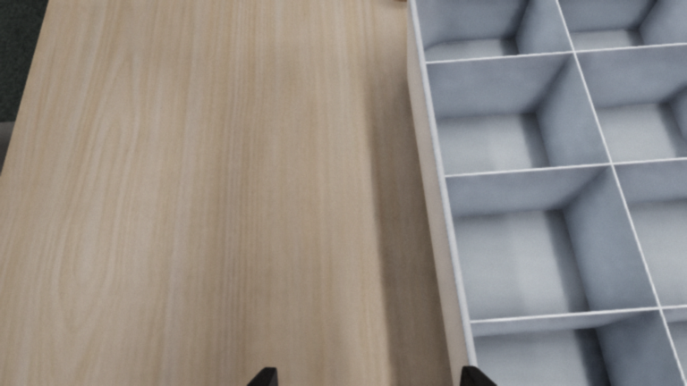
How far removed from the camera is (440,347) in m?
0.23

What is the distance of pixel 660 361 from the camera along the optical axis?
177 millimetres

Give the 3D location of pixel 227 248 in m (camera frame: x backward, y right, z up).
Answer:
(-0.253, -0.063, -0.031)

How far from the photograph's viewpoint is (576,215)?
0.763 feet

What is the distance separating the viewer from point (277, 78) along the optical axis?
0.973 ft

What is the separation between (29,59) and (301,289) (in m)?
1.15

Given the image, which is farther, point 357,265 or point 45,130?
point 45,130

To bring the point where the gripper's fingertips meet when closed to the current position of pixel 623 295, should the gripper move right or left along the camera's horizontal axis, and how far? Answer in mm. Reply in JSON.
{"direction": "right", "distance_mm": 114}

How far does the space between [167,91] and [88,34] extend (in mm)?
79

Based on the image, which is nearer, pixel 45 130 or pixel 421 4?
pixel 421 4

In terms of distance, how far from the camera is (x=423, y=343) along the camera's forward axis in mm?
230

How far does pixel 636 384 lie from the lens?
0.19 m

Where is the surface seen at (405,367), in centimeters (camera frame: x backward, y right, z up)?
(-22.6, 3.0, -8.5)

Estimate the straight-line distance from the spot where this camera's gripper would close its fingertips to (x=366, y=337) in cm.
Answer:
12.9

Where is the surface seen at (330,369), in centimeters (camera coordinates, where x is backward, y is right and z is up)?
(-22.7, -0.6, -8.6)

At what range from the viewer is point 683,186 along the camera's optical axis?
22.9cm

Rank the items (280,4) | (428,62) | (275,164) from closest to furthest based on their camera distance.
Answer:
1. (428,62)
2. (275,164)
3. (280,4)

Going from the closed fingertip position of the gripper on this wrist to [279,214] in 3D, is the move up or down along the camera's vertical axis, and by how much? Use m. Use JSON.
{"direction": "up", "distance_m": 0.033}

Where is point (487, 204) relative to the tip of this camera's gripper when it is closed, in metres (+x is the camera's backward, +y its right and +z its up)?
(-0.127, 0.067, 0.039)

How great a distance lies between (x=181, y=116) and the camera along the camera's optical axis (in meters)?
0.29

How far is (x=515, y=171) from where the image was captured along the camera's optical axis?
200mm

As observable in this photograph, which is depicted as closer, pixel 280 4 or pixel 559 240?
pixel 559 240

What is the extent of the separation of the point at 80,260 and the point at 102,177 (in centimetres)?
5.0

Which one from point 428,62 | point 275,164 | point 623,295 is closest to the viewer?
point 623,295

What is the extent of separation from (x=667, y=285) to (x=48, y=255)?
32.4cm

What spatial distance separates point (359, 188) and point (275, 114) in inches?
2.80

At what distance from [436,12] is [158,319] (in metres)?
0.23
